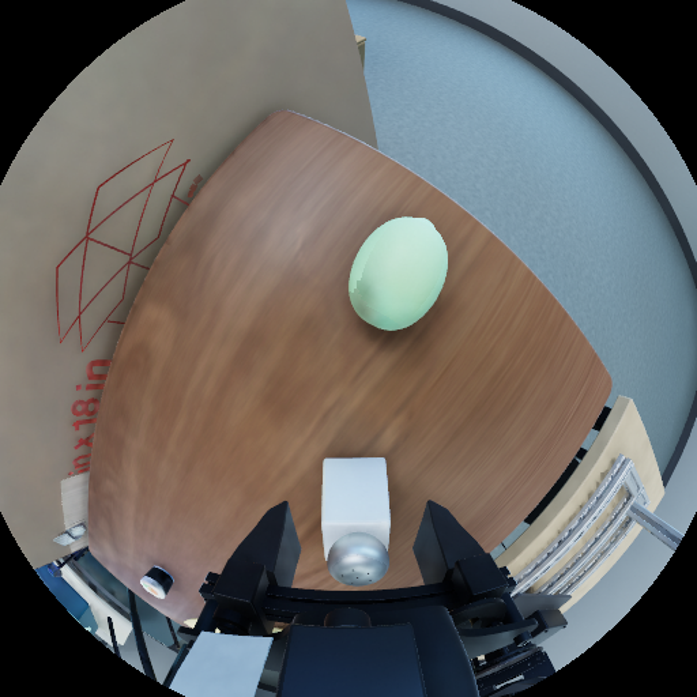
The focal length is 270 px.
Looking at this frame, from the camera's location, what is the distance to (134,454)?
0.15 metres

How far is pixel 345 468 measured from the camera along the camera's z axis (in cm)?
13.5

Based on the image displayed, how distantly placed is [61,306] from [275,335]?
148mm

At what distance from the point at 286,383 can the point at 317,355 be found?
2.4 cm

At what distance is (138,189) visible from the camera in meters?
0.10

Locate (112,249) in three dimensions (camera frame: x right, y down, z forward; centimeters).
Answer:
(-14.8, -6.2, 11.1)

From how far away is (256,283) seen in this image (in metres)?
0.14

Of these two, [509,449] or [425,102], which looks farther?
[425,102]

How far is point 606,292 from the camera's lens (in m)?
0.80

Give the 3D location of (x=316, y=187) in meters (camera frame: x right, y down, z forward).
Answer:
(-0.019, -0.095, 0.136)

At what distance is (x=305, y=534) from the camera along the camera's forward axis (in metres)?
0.15

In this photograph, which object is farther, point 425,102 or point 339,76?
point 425,102

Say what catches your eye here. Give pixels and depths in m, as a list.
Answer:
- white shaker [349,545]: 0.082 m

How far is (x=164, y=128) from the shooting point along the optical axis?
0.288 feet

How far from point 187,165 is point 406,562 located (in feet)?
1.06

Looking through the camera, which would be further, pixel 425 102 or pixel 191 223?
pixel 425 102

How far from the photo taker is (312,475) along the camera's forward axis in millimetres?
149

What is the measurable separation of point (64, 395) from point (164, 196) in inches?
6.57
